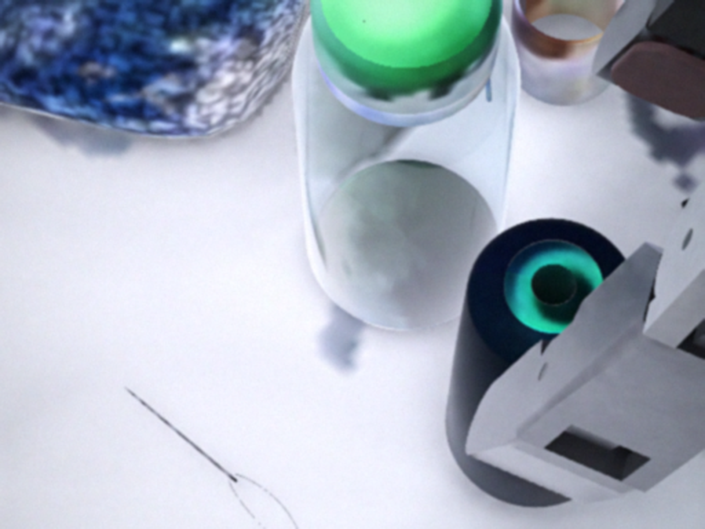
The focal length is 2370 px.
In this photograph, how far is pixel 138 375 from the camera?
77.1 centimetres

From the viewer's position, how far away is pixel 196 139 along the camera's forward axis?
2.647ft

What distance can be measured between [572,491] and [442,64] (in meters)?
0.120

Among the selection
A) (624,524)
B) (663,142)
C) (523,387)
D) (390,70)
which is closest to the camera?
(523,387)

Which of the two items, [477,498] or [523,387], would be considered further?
[477,498]

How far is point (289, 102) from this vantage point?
0.812 meters

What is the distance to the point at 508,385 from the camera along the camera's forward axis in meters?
0.593

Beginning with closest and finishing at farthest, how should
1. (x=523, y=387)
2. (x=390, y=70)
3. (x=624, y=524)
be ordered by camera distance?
(x=523, y=387) → (x=390, y=70) → (x=624, y=524)

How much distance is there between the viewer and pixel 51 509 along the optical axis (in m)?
0.753

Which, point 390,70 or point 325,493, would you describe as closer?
point 390,70

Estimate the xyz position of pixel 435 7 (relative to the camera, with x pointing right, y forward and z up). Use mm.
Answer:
(22, 637, 69)

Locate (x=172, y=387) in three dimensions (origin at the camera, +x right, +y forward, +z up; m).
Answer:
(-0.058, 0.769, -0.040)

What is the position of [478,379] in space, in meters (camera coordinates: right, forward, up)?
(0.036, 0.680, -0.033)

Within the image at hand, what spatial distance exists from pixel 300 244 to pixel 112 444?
0.093 m

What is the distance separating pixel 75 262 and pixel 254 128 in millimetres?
77

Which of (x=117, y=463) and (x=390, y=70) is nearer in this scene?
(x=390, y=70)

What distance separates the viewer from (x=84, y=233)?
0.793 meters

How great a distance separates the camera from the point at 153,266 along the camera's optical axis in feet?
2.583

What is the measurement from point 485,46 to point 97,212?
0.206 metres

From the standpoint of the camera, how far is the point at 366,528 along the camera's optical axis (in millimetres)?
748

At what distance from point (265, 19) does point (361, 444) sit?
146 mm

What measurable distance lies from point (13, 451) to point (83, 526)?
0.115ft

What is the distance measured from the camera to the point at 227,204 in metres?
0.796
